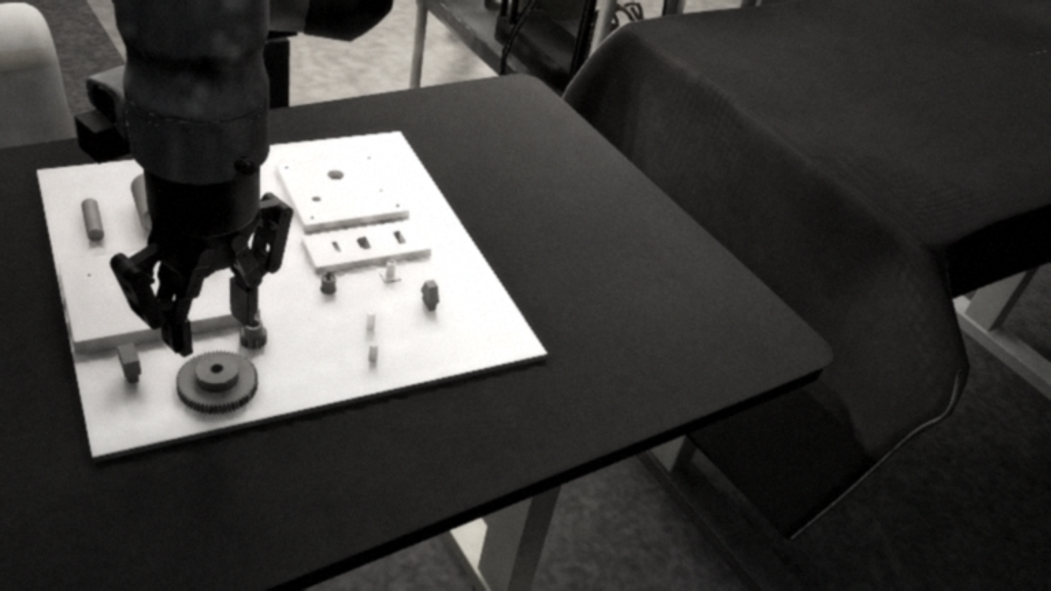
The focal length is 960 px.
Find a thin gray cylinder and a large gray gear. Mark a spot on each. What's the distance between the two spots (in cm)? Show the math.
Thin gray cylinder: at (95, 222), depth ≈ 88.4 cm
Large gray gear: at (204, 383), depth ≈ 75.3 cm
Offset in the image plane ≈ 20.0 cm
Depth offset = 88.4 − 75.3 = 13.1 cm
Distance = √(offset in the image plane² + depth offset²) = √(20.0² + 13.1²) = 23.9 cm
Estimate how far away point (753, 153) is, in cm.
131.3
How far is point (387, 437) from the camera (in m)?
0.775
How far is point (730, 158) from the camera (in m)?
1.352
